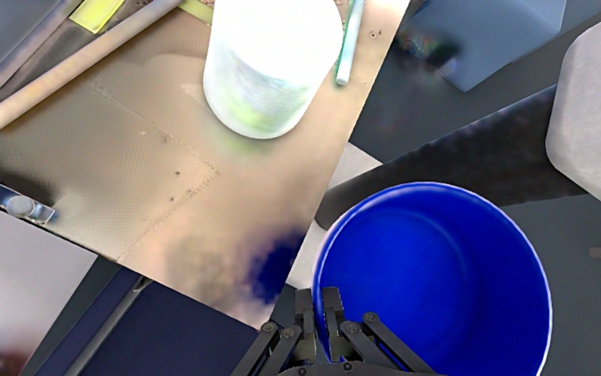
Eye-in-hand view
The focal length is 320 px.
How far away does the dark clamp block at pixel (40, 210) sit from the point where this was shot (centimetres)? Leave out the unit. 22
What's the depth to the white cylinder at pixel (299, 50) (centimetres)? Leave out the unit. 22
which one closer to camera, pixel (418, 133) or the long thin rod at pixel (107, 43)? long thin rod at pixel (107, 43)
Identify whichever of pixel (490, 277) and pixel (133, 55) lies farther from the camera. pixel (133, 55)
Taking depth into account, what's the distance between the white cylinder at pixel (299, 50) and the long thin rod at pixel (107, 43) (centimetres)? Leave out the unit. 17
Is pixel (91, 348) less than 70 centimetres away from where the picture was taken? yes
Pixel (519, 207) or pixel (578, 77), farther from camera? pixel (519, 207)
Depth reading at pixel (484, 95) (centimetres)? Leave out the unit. 167
